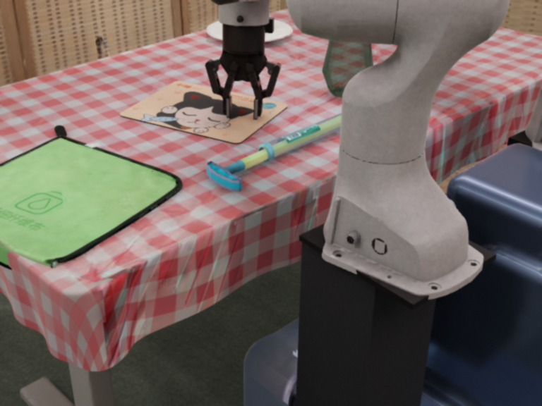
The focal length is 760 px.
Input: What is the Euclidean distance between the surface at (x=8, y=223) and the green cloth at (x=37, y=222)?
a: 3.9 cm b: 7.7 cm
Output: a
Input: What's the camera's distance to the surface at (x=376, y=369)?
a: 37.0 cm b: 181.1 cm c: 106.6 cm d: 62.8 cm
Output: c
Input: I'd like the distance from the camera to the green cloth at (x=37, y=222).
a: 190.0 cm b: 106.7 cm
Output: b
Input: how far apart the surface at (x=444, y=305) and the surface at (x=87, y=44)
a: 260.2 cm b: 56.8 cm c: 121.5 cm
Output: c
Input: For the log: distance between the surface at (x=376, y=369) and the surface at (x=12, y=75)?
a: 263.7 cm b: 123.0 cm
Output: b
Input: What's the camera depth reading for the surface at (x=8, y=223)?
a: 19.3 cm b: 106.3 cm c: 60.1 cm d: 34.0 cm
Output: b
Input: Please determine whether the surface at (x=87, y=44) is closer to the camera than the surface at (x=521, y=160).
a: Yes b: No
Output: b
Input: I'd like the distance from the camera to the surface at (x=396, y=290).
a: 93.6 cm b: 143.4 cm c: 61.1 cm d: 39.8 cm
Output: a
